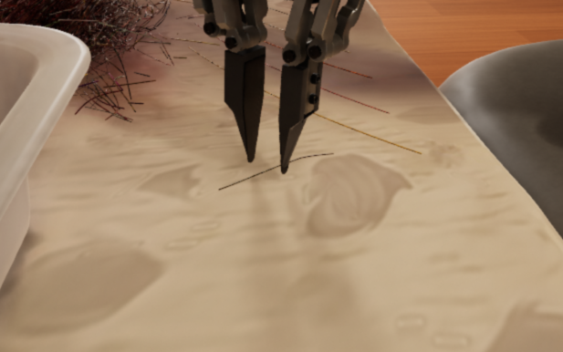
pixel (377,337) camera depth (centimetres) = 21.1
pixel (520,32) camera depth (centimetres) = 138.3
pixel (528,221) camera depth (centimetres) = 27.1
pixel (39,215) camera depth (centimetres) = 26.9
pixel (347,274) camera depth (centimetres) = 23.9
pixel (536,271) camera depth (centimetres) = 24.2
